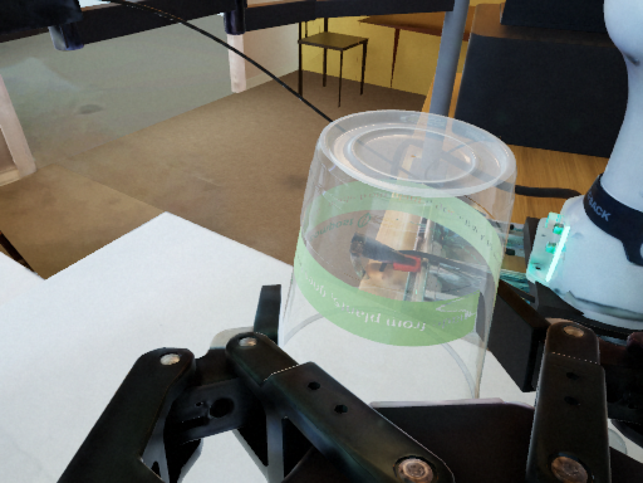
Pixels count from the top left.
What is the true 3D distance from pixel (605, 310) to pixel (412, 403), in mm? Answer in JSON.
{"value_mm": 517}
What is the true 3D distance from pixel (482, 33) to pixel (69, 338), in mm? Answer in JSON.
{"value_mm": 985}
What is the true 3D distance from pixel (133, 406) to pixel (410, 443), in mm? Answer in JSON.
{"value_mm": 56}
Range to pixel (69, 338), in mm? Answer in JSON.
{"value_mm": 270}
Tell me how far into the scene pixel (482, 33) sits, measured from the camera. In mm, please. Answer in JSON.
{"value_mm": 966}
I'm checking: pixel (410, 443) further than 40 mm from the camera? Answer in JSON.
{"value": true}
Of the two, pixel (605, 310) and pixel (133, 406), which is closest to the camera? Answer in JSON.
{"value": "pixel (133, 406)"}
